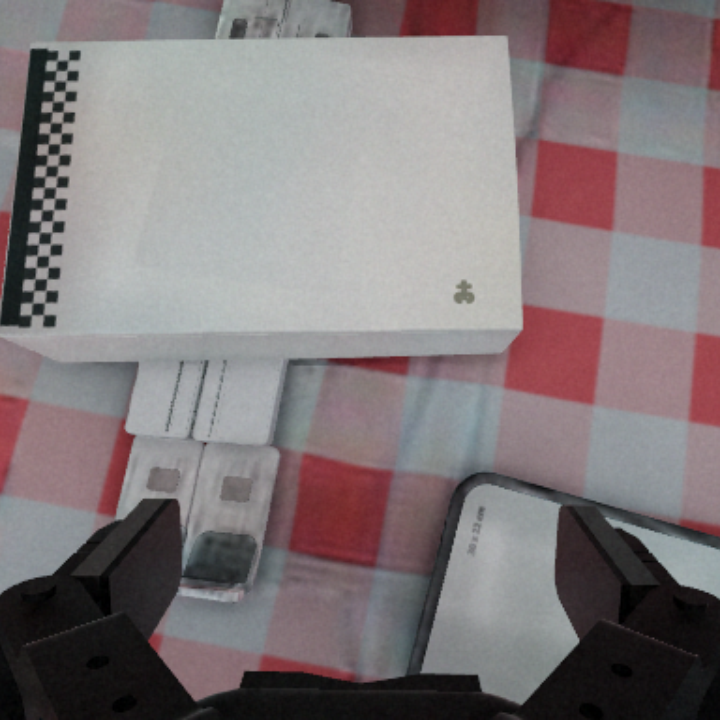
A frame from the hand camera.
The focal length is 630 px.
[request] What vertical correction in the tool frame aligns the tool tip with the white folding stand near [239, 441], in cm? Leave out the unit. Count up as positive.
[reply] -1.3
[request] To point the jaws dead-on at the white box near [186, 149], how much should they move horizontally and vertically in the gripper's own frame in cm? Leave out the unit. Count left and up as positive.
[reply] [+7.0, +10.2]
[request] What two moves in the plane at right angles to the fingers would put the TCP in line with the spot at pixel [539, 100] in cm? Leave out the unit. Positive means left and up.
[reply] [-7.9, +13.7]
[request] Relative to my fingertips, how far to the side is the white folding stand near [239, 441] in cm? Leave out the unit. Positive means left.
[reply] +5.6
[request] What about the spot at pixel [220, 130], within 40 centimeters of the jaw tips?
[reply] Yes
